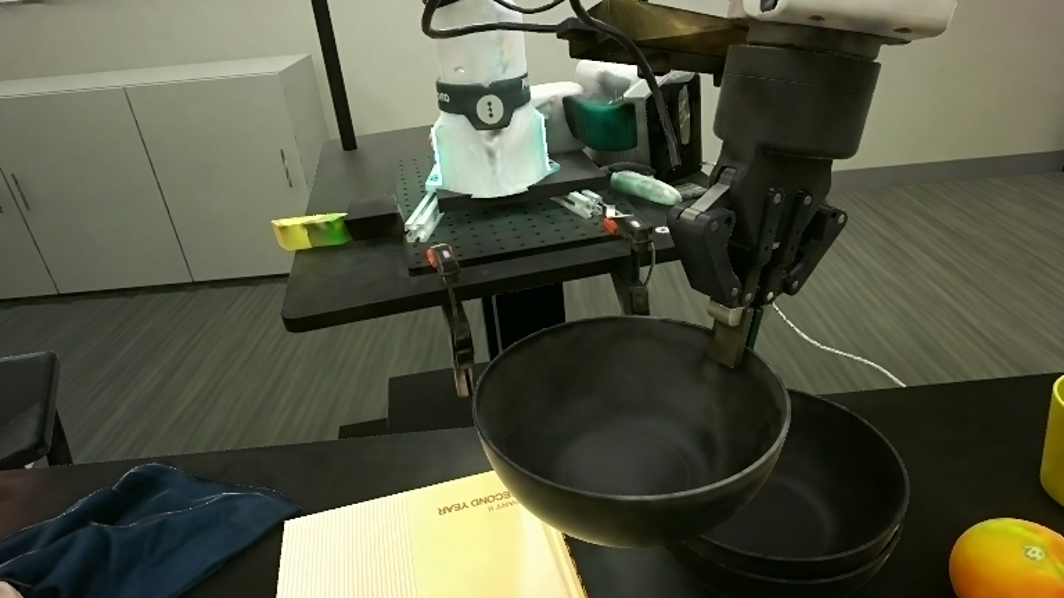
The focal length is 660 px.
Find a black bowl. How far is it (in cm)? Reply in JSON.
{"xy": [632, 454], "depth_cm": 39.6}
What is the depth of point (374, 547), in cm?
44.6
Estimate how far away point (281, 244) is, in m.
0.895
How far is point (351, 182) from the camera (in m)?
1.120
